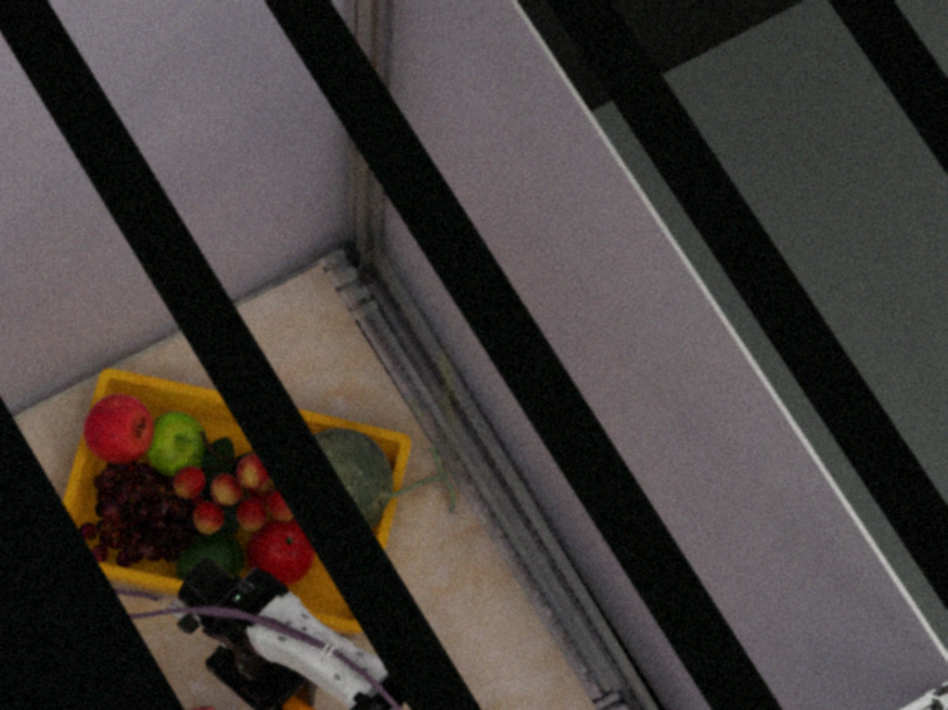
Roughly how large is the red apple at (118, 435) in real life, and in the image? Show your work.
Actual size ≈ 8.2 cm
Edges: (118, 392), (118, 464)
Size in the image = 464 - 392 = 72 px
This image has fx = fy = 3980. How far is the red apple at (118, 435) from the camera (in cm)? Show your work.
Depth = focal length * actual size / size in the image = 3980 * 8.2 / 72 = 453.3 cm
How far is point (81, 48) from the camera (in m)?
4.025
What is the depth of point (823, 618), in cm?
391.8
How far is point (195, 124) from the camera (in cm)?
431.8
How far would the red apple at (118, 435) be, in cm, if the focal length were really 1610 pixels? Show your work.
Depth = focal length * actual size / size in the image = 1610 * 8.2 / 72 = 183.4 cm
